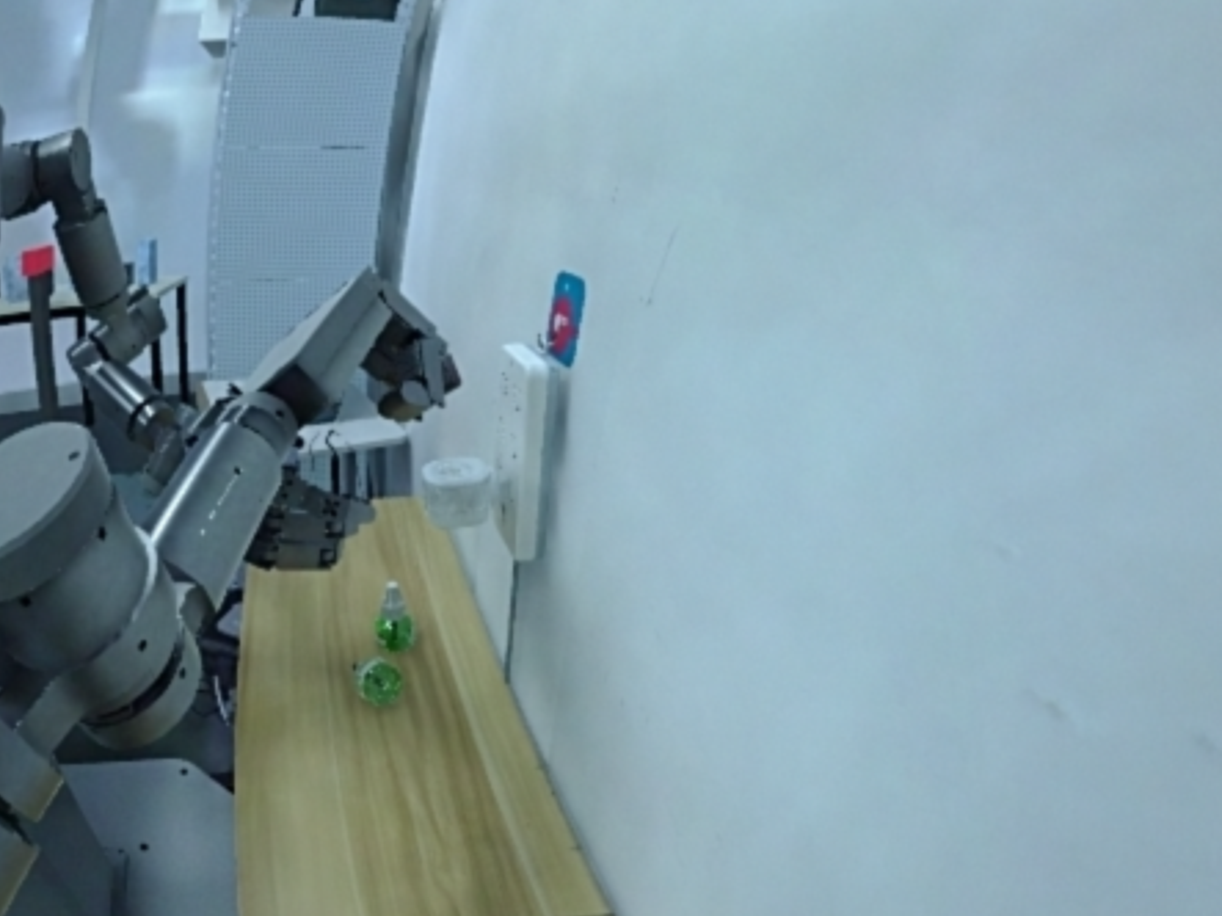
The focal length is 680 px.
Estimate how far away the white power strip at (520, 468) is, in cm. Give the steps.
True size ~ 18.7 cm
Edge pixels: (513, 560), (531, 344)
Apparent size = sqrt((531 - 513)**2 + (560 - 344)**2) = 217 px
Distance from the camera = focal length * true size / apparent size = 680 * 18.7 / 217 = 58.6 cm
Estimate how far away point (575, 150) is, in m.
0.508
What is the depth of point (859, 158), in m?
0.241
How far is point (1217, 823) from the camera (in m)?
0.135
